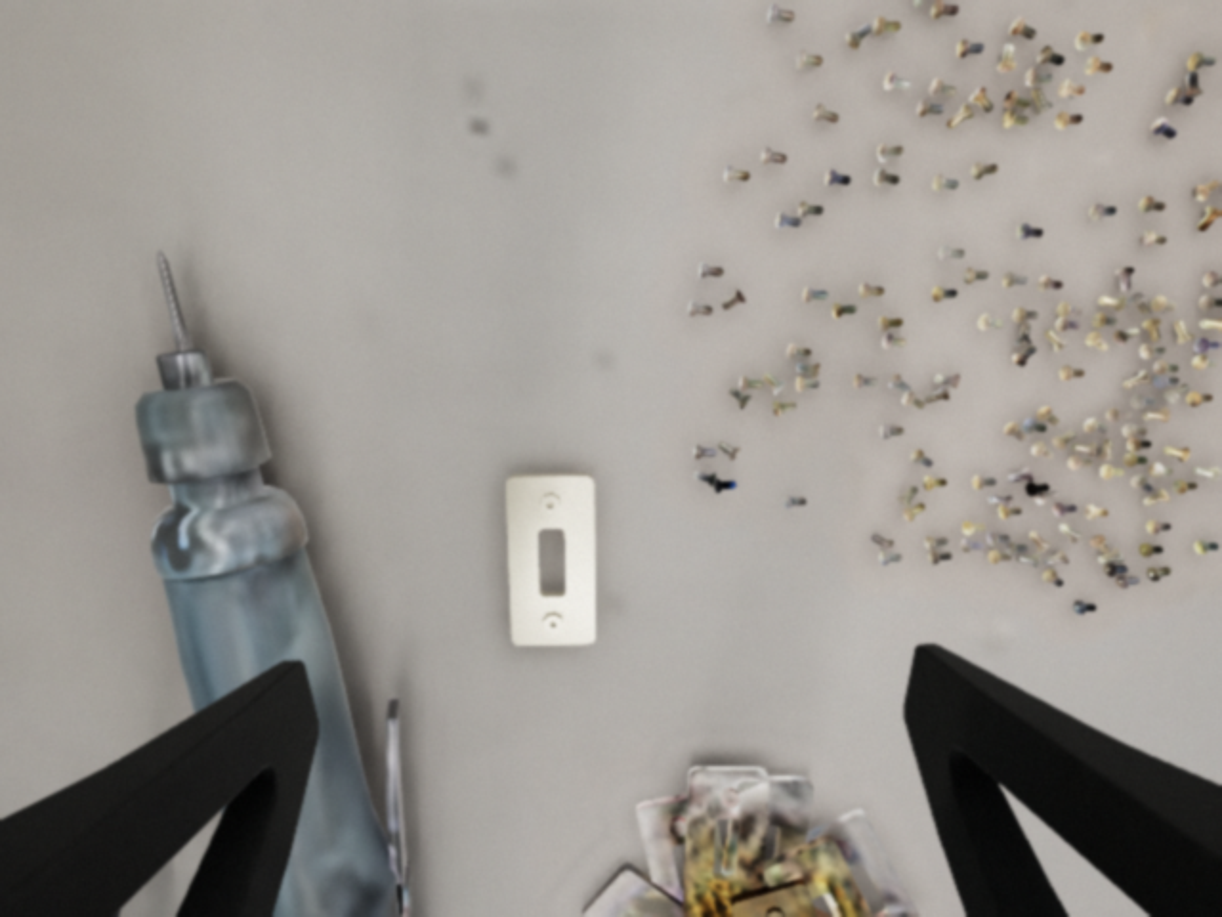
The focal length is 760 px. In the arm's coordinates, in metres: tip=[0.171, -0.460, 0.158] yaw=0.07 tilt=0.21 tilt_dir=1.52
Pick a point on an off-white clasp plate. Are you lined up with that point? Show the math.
Off-white clasp plate: pixel (535, 621)
Spot straight below the gripper: (597, 505)
Error right in the picture ≈ -0.017 m
Error up in the picture ≈ -0.031 m
Picture right, in the arm's axes = (cos(yaw), sin(yaw)) = (cos(0.07), sin(0.07)) = (0.998, 0.070)
Picture up, in the arm's axes = (-sin(yaw), cos(yaw)) = (-0.070, 0.998)
Move = error right × picture right + error up × picture up = -0.017 × (0.998, 0.070) + (-0.031) × (-0.070, 0.998) = (-0.015, -0.032) m
Target = tip + move = (0.171, -0.460) + (-0.015, -0.032) = (0.156, -0.492) m
Distance to move = √((-0.015)² + (-0.032)²) = 0.035 m
Lined up (within 0.02 m)? 0.035 ≥ 0.02, so no
